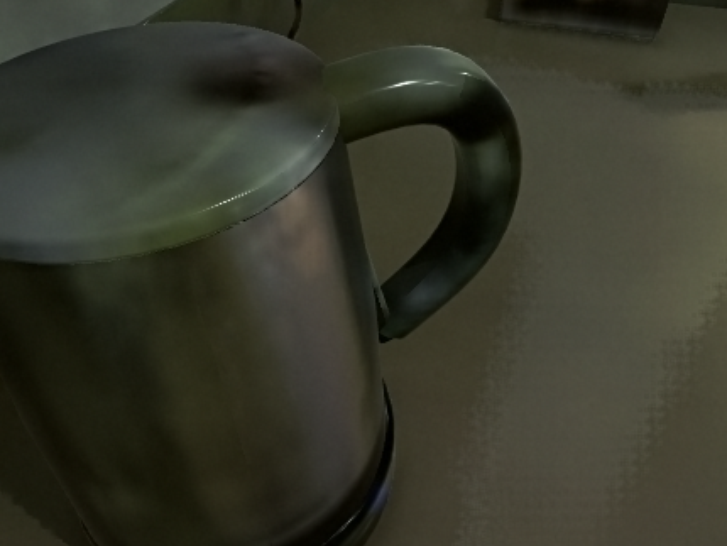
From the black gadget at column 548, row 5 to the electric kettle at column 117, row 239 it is 25 inches.
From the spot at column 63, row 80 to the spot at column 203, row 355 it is 4 inches.
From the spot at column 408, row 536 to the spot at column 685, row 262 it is 10 inches.
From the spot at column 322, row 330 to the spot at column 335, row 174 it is 2 inches.
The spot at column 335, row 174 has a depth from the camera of 7 inches.
